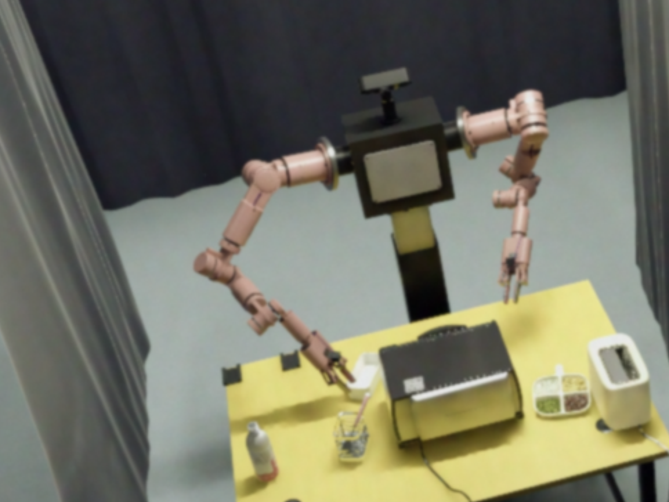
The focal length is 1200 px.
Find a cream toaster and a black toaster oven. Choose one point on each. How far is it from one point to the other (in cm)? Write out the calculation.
Cream toaster: at (630, 404), depth ≈ 328.1 cm
Black toaster oven: at (436, 397), depth ≈ 327.2 cm
Offset in the image plane ≈ 53.3 cm
Depth offset = 328.1 - 327.2 = 0.9 cm
Straight-line distance = √(offset in the image plane² + depth offset²) = √(53.3² + 0.9²) = 53.3 cm
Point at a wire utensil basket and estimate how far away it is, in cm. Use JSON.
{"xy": [361, 439], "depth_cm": 342.9}
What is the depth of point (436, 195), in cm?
374.3
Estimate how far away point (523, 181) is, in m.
3.805
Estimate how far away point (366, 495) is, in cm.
326.5
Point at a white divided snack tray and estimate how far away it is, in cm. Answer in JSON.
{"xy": [563, 394], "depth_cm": 345.9}
